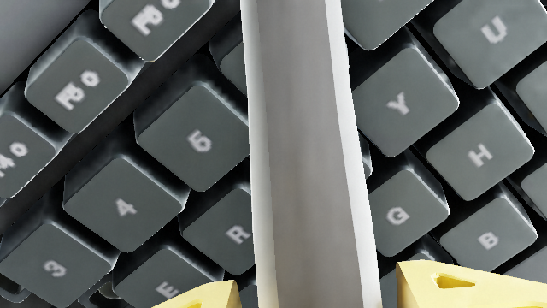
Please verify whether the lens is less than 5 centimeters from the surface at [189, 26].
no

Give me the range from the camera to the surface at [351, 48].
11.4 centimeters

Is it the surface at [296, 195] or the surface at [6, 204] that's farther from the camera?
the surface at [6, 204]

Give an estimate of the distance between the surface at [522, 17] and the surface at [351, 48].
3.1 centimeters

